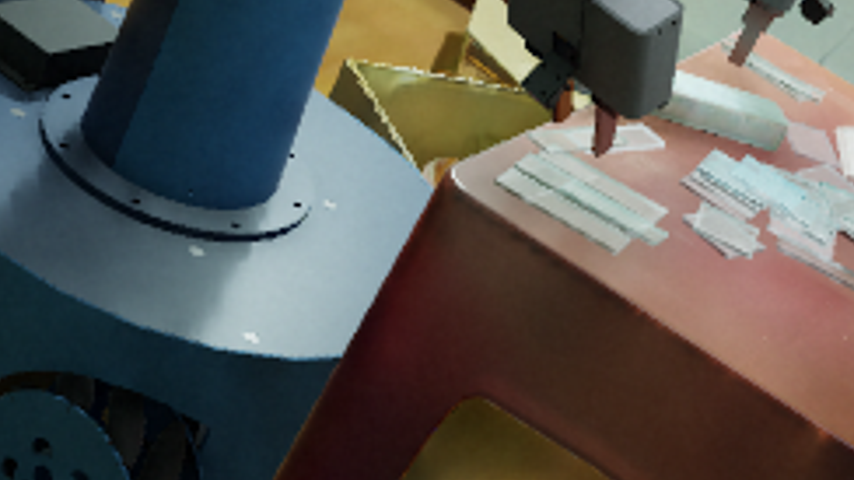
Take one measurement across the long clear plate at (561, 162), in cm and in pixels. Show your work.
Physical size ~ 9.3 cm
Opposite edges: (552, 154), (661, 217)
Apparent size = sqrt((661 - 552)**2 + (217 - 154)**2) = 126 px
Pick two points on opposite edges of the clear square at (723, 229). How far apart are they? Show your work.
Physical size ~ 4.9 cm
Opposite edges: (696, 215), (755, 245)
Apparent size = sqrt((755 - 696)**2 + (245 - 215)**2) = 66 px
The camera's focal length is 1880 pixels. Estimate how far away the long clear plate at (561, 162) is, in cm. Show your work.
Depth = focal length * physical size / apparent size = 1880 * 9.3 / 126 = 138.8 cm
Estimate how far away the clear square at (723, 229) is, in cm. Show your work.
Depth = focal length * physical size / apparent size = 1880 * 4.9 / 66 = 139.6 cm
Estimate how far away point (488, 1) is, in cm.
245.5
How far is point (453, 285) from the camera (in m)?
1.29
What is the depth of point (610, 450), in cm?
126.3
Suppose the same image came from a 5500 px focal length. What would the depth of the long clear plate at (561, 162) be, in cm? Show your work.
Depth = focal length * physical size / apparent size = 5500 * 9.3 / 126 = 406.0 cm
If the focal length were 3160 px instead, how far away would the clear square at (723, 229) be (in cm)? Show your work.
Depth = focal length * physical size / apparent size = 3160 * 4.9 / 66 = 234.6 cm
